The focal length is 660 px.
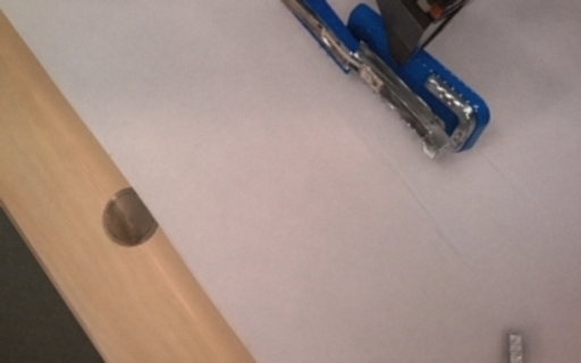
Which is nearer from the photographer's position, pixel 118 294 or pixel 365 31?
pixel 365 31

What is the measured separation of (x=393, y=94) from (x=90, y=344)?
907mm

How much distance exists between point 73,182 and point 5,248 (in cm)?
77.2

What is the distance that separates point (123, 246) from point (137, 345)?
84 mm

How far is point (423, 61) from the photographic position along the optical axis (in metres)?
0.480

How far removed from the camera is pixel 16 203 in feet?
1.941

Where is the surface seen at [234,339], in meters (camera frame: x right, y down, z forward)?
(-0.046, 0.129, 0.539)

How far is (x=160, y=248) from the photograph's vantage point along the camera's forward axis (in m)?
0.564

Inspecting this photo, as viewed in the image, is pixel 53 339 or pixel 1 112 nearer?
pixel 1 112

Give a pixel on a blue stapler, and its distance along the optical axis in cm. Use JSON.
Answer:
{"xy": [441, 129], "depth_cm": 47.6}

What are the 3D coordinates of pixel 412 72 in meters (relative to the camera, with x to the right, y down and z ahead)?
(0.091, -0.082, 0.492)

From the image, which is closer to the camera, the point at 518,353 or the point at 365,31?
the point at 518,353

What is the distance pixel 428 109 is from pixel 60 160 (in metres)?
0.329

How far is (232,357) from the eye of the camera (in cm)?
53.7

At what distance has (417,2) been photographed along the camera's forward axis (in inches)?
16.35

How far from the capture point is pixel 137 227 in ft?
1.864

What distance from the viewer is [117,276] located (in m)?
0.565

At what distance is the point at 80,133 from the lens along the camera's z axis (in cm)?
59.6
